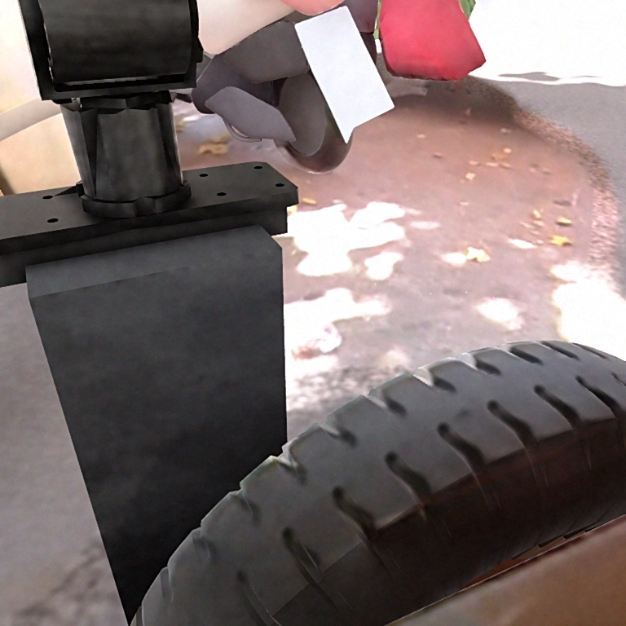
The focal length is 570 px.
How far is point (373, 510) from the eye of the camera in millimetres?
266

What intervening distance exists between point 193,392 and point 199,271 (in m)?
0.09

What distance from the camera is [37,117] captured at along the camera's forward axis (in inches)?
27.41

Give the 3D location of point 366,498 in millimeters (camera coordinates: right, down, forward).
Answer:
(26, 89, 271)

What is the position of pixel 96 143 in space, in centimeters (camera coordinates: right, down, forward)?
(-12.0, -9.4, 31.4)

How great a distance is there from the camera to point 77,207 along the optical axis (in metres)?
0.34

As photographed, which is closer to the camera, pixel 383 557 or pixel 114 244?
pixel 383 557

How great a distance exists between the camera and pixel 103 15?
259mm

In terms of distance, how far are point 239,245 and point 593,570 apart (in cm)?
24.3

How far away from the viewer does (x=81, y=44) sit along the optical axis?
0.862 ft

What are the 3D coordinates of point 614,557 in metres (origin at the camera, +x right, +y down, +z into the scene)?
(0.096, 0.078, 0.181)

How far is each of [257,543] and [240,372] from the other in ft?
0.39

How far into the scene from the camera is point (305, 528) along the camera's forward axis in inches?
10.79

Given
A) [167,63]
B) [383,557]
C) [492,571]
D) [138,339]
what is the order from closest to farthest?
[383,557], [167,63], [138,339], [492,571]

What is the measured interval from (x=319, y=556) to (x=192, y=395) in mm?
143

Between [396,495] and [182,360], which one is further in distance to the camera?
[182,360]

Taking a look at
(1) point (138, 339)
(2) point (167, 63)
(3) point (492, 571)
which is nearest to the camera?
(2) point (167, 63)

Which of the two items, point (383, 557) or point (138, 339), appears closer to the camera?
point (383, 557)

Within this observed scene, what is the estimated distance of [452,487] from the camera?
0.877ft

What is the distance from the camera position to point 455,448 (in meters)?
0.28

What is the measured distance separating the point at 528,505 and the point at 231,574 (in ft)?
0.49

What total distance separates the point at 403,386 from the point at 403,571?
0.10m

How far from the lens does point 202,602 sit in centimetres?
28.4
